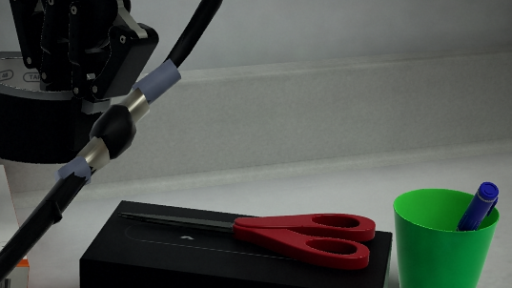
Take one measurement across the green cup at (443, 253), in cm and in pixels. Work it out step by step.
Actual span ~ 6.6 cm
Edges: (396, 253), (488, 253)
Apparent span = 488 - 396 = 92 px
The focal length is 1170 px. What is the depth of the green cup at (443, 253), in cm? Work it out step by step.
Distance = focal length * actual span / apparent span = 1170 * 6.6 / 92 = 83.9 cm
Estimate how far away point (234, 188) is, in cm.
109.0
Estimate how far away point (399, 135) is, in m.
1.159
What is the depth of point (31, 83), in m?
0.921
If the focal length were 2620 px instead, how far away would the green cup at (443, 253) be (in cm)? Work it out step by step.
Distance = focal length * actual span / apparent span = 2620 * 6.6 / 92 = 188.0 cm
